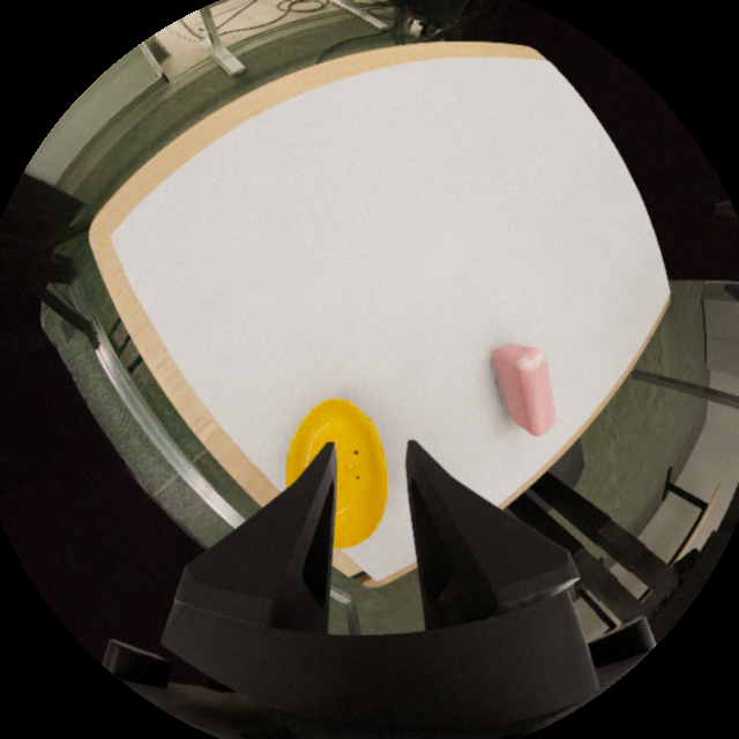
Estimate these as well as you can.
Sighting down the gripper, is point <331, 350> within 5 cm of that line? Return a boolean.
true
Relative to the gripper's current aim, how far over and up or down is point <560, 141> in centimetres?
right: 26.1 cm; up: 25.2 cm
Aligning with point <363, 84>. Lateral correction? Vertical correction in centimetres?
left: 0.2 cm; up: 25.8 cm
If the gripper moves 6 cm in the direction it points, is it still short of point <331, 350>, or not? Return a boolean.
true
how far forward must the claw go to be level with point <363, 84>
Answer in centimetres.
20.8 cm
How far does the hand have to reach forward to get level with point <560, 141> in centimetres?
24.1 cm
